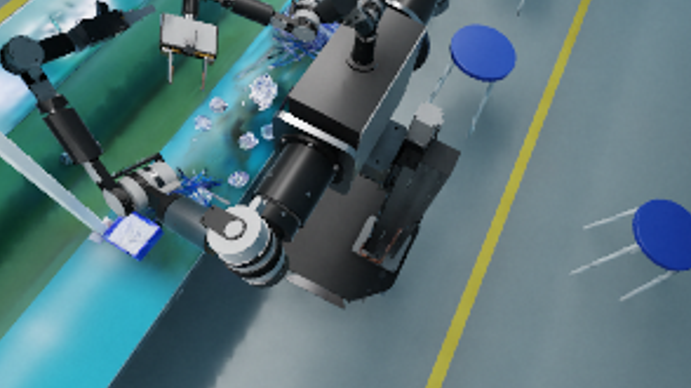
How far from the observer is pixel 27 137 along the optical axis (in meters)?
1.321

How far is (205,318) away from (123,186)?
981 millimetres

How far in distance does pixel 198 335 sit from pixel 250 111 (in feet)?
3.238

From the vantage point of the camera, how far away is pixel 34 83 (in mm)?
965

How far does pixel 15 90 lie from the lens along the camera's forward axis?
54.24 inches

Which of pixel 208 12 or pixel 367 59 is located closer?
pixel 367 59

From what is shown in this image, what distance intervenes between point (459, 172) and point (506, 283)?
61.9 centimetres

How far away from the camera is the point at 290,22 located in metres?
1.381

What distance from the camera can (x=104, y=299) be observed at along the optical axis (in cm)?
114.8

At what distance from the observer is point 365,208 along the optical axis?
179.8 cm

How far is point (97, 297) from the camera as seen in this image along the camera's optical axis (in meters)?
1.149

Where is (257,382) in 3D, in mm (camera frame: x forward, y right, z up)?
(1780, -347, -770)

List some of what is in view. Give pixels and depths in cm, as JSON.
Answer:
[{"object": "blue square container", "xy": [130, 231], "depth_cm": 120.4}]

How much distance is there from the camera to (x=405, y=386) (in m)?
1.813

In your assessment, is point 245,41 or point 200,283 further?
point 200,283

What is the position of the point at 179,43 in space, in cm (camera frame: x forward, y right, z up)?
(123.3, -42.9, 39.2)

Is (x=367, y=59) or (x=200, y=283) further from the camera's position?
(x=200, y=283)

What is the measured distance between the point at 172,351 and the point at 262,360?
35.5cm
